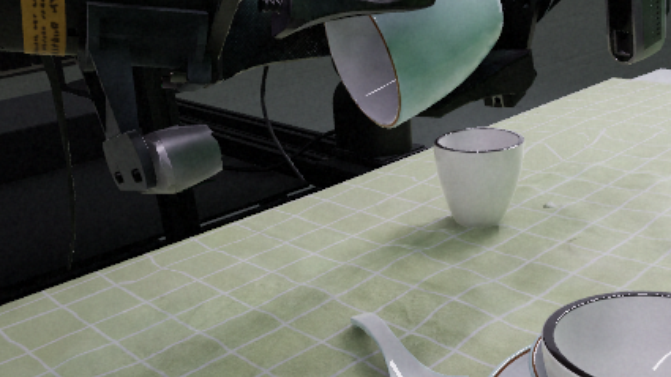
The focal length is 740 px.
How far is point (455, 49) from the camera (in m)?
0.351
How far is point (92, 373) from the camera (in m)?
0.488
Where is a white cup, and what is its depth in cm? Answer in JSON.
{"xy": [463, 177], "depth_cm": 61.8}
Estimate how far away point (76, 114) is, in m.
1.099
